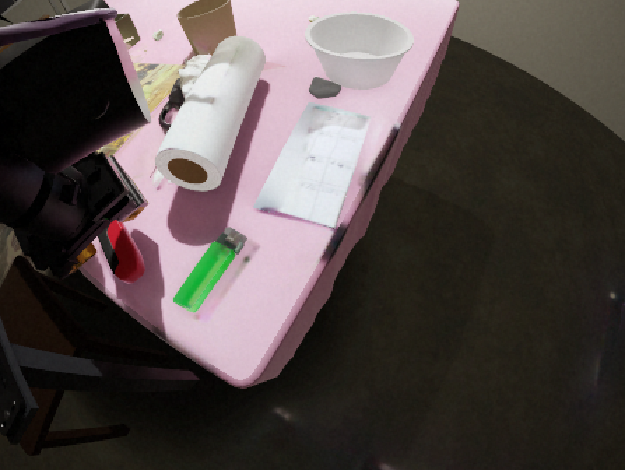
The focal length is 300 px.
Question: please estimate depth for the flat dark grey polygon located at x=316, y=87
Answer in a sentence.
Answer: Judging by eye, the flat dark grey polygon located at x=316, y=87 is 338 mm from the camera.

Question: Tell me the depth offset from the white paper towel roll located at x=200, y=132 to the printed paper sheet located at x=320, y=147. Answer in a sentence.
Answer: The depth gap between the white paper towel roll located at x=200, y=132 and the farther printed paper sheet located at x=320, y=147 is 59 mm.

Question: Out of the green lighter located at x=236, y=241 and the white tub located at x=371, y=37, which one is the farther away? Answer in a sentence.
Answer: Between the green lighter located at x=236, y=241 and the white tub located at x=371, y=37, the object deeper in the scene is the white tub.

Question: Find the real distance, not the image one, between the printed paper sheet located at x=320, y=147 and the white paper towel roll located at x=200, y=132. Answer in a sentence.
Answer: A straight line from the printed paper sheet located at x=320, y=147 to the white paper towel roll located at x=200, y=132 would be 121 mm long.

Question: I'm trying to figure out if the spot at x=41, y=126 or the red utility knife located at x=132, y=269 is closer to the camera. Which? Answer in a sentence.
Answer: Depth-wise, of the spot at x=41, y=126 and the red utility knife located at x=132, y=269, the nearer is the spot at x=41, y=126.

